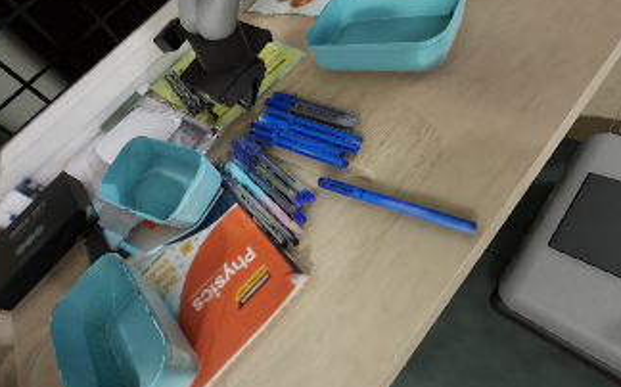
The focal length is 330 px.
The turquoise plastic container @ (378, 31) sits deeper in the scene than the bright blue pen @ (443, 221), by 6.2 inches.
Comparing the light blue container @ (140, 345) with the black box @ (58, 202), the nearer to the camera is the light blue container.
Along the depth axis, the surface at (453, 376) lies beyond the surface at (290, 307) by 23.3 inches.
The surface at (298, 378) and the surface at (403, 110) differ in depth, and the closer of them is the surface at (298, 378).
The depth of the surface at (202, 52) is 12.0 inches.
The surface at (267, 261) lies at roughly 13.0 inches from the camera.
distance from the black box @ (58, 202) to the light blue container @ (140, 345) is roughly 10.8 inches
